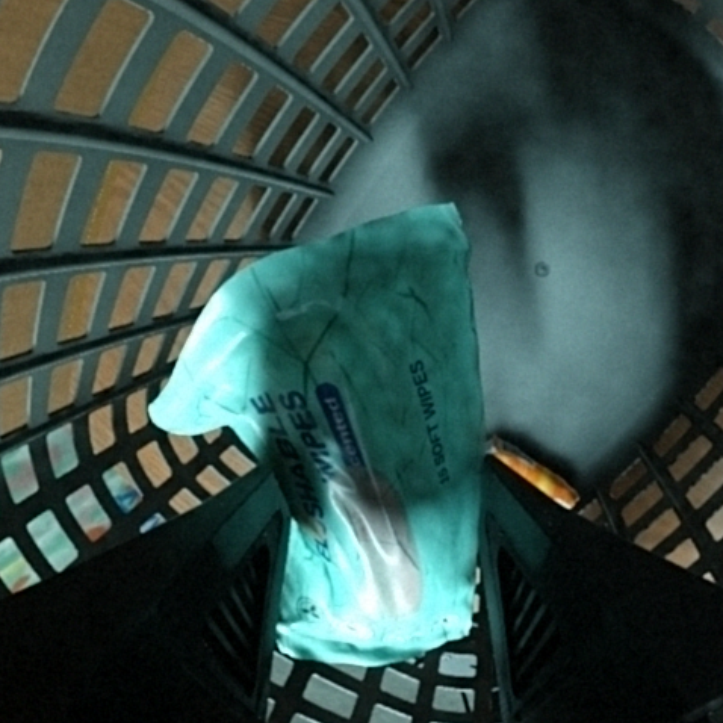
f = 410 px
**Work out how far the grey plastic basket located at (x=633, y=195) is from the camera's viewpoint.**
173 millimetres

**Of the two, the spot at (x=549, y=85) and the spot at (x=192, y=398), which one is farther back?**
the spot at (x=549, y=85)

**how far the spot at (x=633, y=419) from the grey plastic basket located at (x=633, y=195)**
133 millimetres

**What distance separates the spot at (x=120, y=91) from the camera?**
70 millimetres

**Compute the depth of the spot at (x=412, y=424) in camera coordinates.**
74 millimetres

